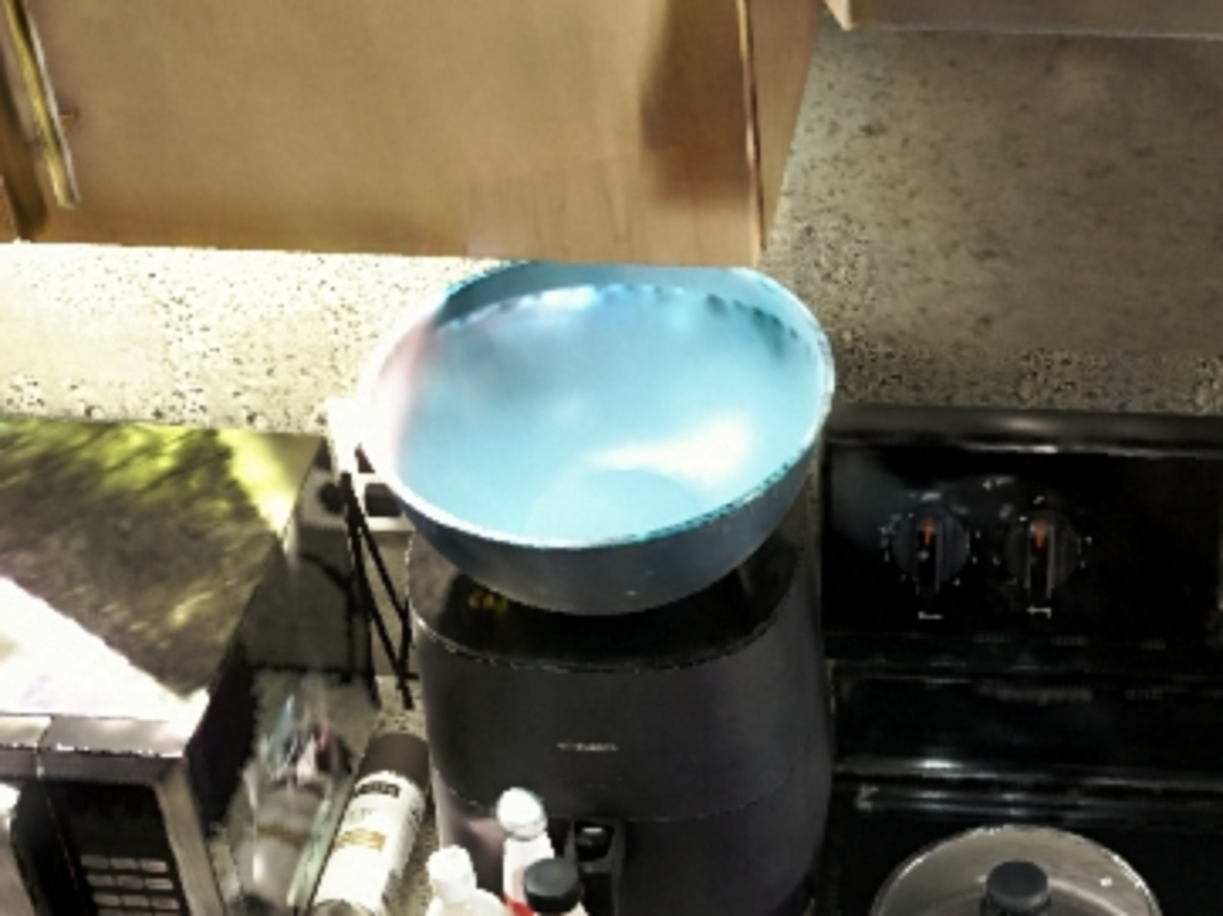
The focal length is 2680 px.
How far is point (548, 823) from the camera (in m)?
1.751
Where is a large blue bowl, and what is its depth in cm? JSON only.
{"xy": [640, 424], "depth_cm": 178.2}
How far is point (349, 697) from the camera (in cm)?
194.2
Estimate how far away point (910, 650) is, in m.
1.815
